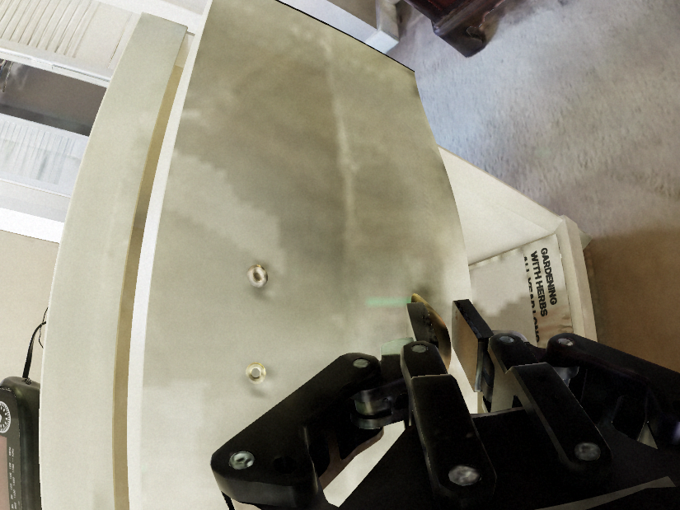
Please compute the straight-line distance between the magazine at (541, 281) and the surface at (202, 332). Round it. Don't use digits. Twenty-one inches
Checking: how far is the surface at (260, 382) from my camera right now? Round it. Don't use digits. Five inches
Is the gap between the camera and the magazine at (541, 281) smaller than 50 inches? Yes
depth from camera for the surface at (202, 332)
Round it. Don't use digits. Five inches
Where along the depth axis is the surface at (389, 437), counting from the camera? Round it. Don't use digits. Six inches
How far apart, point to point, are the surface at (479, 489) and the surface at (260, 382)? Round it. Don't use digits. Three inches
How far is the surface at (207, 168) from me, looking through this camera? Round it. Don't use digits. Six inches
